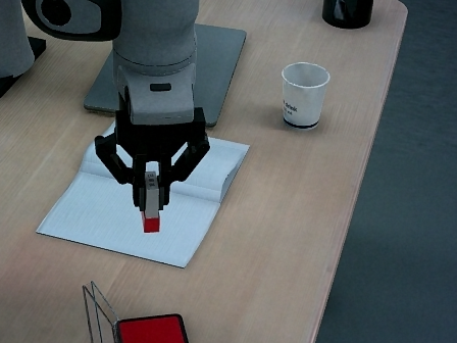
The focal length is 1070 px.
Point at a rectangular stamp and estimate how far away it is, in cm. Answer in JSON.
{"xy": [148, 216], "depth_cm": 124.2}
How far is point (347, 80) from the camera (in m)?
1.778
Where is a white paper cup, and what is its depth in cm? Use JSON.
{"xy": [303, 86], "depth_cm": 167.3}
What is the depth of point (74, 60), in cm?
180.1
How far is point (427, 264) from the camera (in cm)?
248.6
